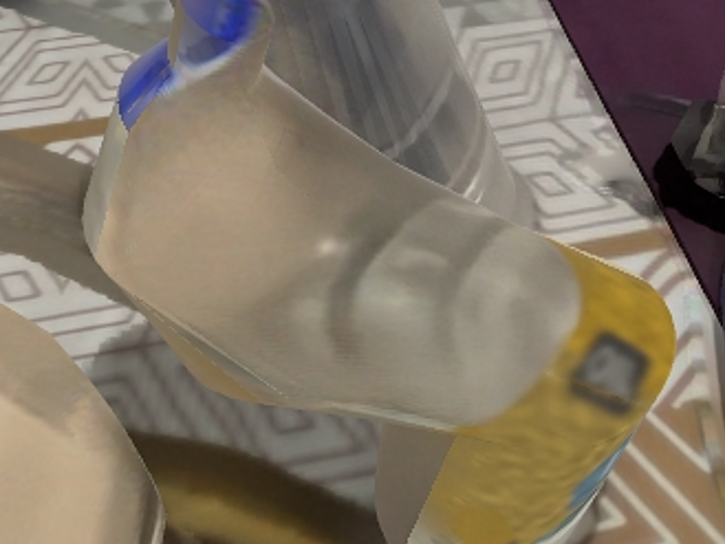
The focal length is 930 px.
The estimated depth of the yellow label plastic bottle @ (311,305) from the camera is 20 cm.
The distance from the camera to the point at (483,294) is 20 cm.
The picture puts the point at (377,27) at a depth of 28 cm.
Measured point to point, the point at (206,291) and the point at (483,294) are 6 cm apart.
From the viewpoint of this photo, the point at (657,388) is 20 cm away.
